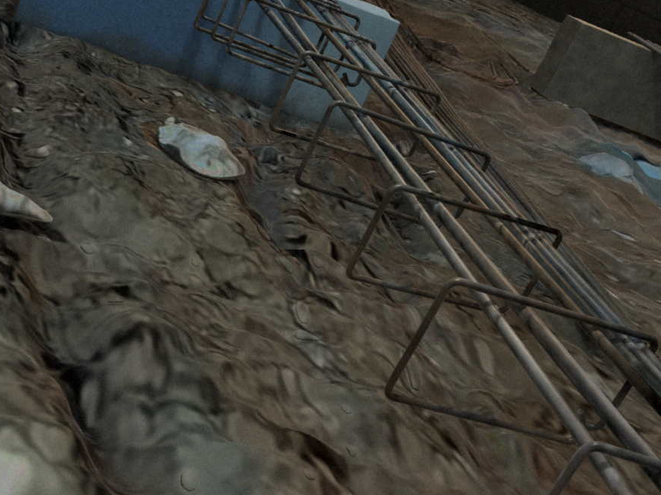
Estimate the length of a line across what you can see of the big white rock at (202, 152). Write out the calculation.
Actual size ≈ 12.6 cm
Edge pixels: (157, 133), (244, 170)
Size in the image = sqrt((244 - 157)^2 + (170 - 133)^2) = 95 px
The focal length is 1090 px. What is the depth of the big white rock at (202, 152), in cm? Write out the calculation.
Distance = focal length * actual size / size in the image = 1090 * 12.6 / 95 = 144.6 cm
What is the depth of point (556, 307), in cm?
77.4
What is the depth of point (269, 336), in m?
1.096
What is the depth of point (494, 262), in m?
1.613
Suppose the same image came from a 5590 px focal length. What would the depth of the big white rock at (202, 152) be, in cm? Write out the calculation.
Distance = focal length * actual size / size in the image = 5590 * 12.6 / 95 = 741.4 cm
